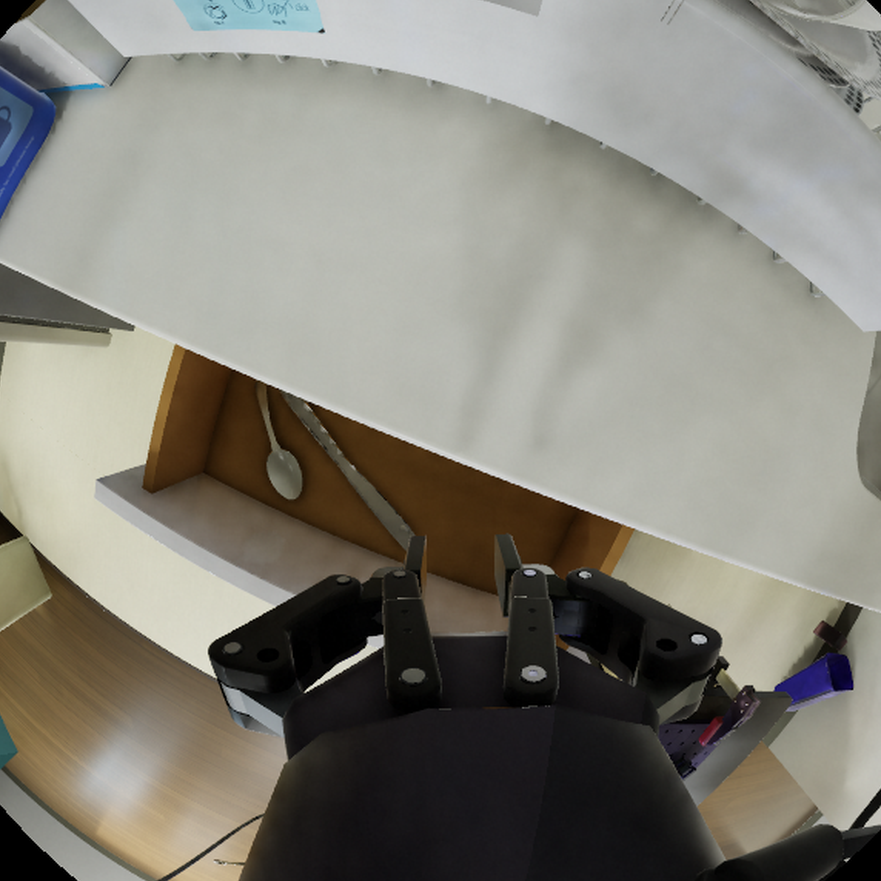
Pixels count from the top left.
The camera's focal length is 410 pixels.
Query: Is the gap between the fingertips and point (482, 421) smaller than 0.04 m? Write 1 for yes and 0 for no.
Result: 0
Query: Straight-line distance, gripper fingertips to the table knife seen at (370, 499)?
Result: The table knife seen at (370, 499) lies roughly 0.206 m from the fingertips.
Query: Is the spoon seen at (290, 489) positioned to the left or right of the gripper in this frame?
Result: Aligning the TCP with the spoon seen at (290, 489) requires a shift to the left.
Query: Is point (136, 512) at a distance of less than 0.13 m from the tips of the gripper fingers? Write 1 for yes and 0 for no.
Result: 0
Query: Is point (207, 62) leftwards compared to the claw? Write 1 for yes and 0 for no.
Result: 1
Query: The spoon seen at (290, 489): still ahead of the fingertips after they advance 0.24 m in the direction they face? Write 1 for yes and 0 for no.
Result: 0
Query: remaining TCP advance to point (207, 62)?
Result: Ignoring sideways offset, point (207, 62) is ahead of the fingertips along the gripper's axis by 0.035 m.
